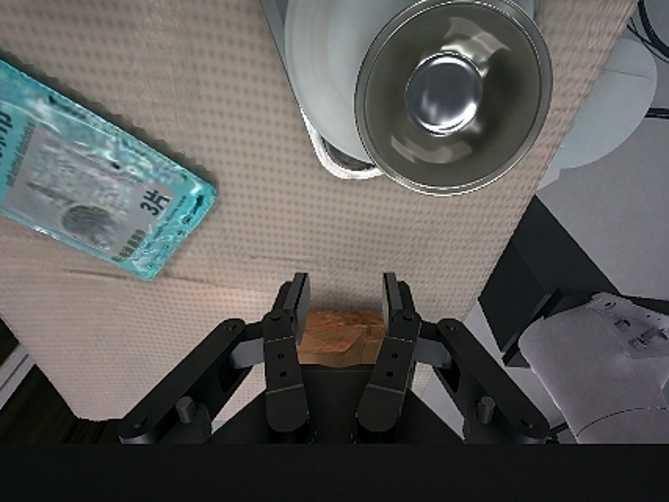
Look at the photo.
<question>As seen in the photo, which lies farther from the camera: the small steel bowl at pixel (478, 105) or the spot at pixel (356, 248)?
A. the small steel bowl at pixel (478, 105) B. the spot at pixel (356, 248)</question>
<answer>B</answer>
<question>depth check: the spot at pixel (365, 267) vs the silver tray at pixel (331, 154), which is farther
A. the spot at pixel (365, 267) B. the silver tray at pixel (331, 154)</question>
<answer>A</answer>
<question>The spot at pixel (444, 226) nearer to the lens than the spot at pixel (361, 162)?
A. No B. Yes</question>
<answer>A</answer>
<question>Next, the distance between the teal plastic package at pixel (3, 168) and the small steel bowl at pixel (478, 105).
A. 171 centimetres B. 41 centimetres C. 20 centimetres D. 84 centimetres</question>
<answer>B</answer>
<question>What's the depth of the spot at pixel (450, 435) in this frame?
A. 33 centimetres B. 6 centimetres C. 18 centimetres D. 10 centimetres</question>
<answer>D</answer>
